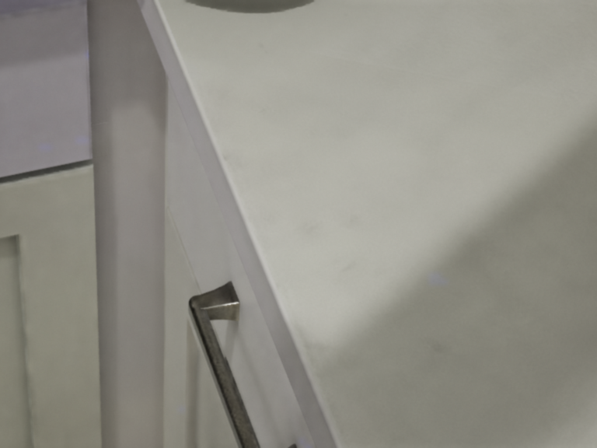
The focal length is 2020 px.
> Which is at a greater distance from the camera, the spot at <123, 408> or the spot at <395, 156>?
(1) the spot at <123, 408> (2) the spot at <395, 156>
(1)
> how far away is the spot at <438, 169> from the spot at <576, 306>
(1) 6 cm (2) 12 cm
(2)
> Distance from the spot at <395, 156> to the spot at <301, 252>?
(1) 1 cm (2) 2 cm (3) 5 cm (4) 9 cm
(4)
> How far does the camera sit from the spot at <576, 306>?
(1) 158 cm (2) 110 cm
(2)
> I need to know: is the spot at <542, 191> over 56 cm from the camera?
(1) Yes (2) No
(1)
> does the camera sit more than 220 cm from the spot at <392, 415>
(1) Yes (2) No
(2)
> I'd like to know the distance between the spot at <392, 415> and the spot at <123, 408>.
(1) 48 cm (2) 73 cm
(2)
